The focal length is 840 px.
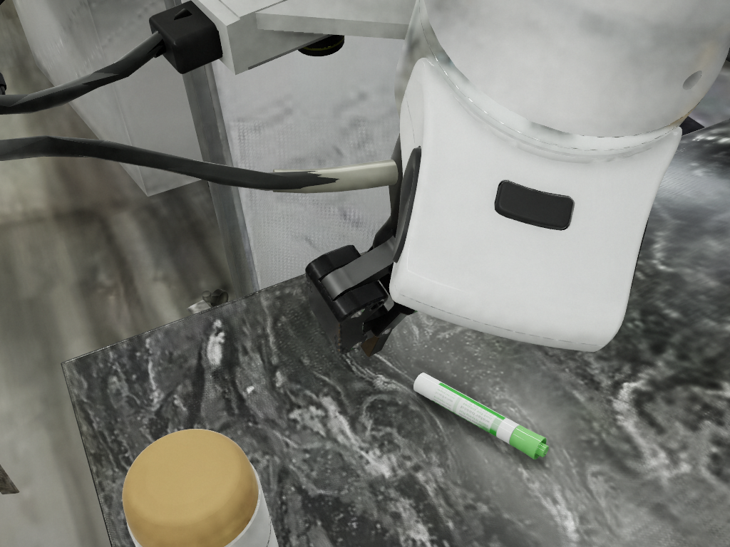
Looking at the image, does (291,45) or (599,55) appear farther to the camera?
(291,45)

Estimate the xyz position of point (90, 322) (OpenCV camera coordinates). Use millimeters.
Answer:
(-724, 129, 2204)

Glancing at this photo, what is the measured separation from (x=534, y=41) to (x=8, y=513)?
6.117 feet

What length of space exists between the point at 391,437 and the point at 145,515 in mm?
226

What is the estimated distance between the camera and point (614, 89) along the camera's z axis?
0.674 feet

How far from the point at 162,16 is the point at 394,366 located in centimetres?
48.2

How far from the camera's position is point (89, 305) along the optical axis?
7.389ft

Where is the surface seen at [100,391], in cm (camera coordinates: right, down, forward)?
(-22.9, 10.2, 72.5)

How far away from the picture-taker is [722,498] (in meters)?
0.60

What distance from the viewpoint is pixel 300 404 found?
27.49 inches

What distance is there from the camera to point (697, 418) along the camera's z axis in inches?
25.95

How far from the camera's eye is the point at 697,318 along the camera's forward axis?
73.8 centimetres

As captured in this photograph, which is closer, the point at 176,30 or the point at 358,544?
the point at 176,30

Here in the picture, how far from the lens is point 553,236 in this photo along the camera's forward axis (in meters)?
0.23

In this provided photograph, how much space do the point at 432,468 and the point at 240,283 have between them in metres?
1.09

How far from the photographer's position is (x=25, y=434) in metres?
1.94
